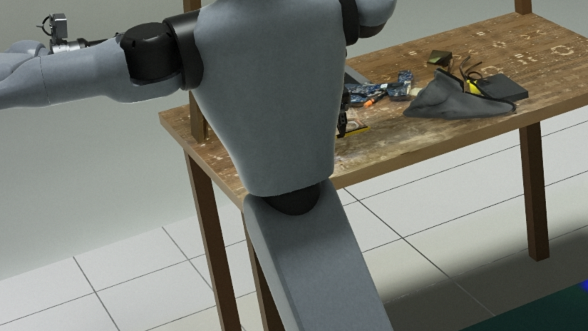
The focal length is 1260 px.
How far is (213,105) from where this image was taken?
2.27m

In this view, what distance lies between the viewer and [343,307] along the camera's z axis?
2.36 m

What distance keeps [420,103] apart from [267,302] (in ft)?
1.88

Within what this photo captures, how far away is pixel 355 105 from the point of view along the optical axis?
9.818 feet

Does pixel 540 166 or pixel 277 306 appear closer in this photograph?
pixel 277 306

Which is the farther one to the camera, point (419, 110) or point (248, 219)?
point (419, 110)

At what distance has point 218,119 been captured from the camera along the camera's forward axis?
2288 mm

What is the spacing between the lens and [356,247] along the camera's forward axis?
2.41 m

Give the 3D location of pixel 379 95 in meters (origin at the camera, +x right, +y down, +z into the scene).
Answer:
(0.204, -0.167, 2.997)

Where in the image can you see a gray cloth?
(457, 105)

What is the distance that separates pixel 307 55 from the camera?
2256 mm

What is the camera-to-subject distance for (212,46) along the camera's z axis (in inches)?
86.74

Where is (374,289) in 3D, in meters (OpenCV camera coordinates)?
(0.152, 0.235, 2.381)

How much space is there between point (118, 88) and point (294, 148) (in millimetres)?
342

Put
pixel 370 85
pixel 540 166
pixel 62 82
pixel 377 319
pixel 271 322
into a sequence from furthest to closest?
pixel 540 166 → pixel 370 85 → pixel 271 322 → pixel 377 319 → pixel 62 82

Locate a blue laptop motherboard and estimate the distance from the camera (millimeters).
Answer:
(403, 85), 3013 millimeters

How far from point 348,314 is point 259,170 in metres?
0.32

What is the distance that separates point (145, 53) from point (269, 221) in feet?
1.38

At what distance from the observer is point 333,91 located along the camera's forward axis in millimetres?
2319
